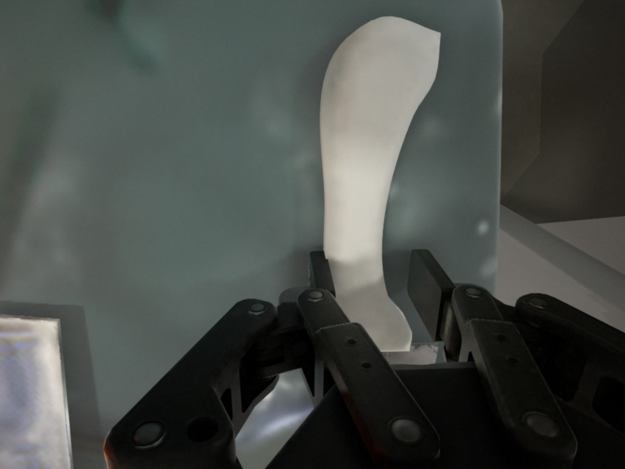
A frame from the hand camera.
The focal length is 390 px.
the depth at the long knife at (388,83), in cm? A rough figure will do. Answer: The depth is 13 centimetres.
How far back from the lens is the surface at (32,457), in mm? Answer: The depth is 187 millimetres.
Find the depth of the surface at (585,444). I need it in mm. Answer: The camera is 76 millimetres from the surface at (585,444).
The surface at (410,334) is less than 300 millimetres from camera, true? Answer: Yes.
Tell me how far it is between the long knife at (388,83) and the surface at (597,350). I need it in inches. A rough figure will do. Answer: They're about 4 inches apart.
